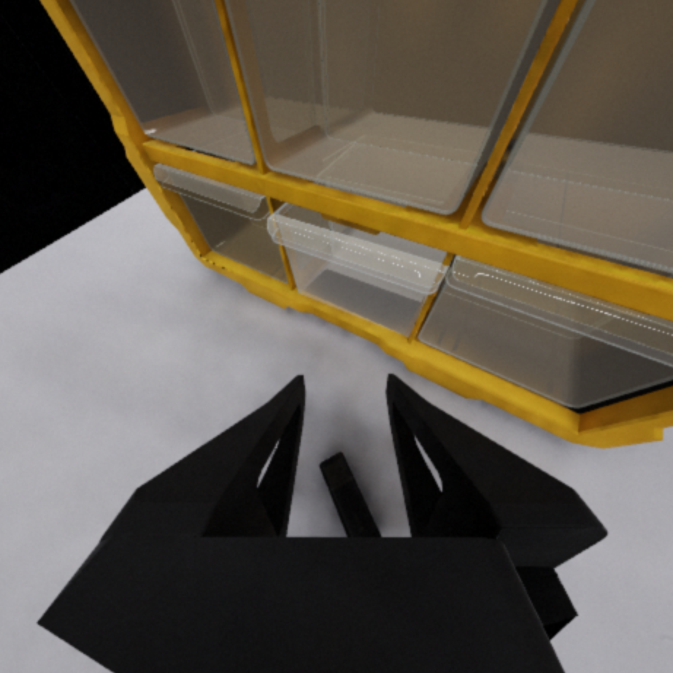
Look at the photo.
Point <126, 127> and point <342, 527>: which one is nearer to the camera?
Point <342, 527>.

Point <295, 295> and the black usb flash drive at <337, 467>: which one is nearer to the camera?
The black usb flash drive at <337, 467>.

Point <145, 416> and point <75, 105>: which one is nearer to the camera?
Point <145, 416>.

What's the camera's distance to point <81, 508>?
13.9 cm.

Tell me the distance between the camera and point <94, 482>.
14.7 cm.

Could you tell me how far apart the black usb flash drive at <337, 467> and point <295, 295> really are?
14.9 cm.

Estimate how far point <75, 105> lies from point <81, 508> in the physical scene.
146.2 cm.

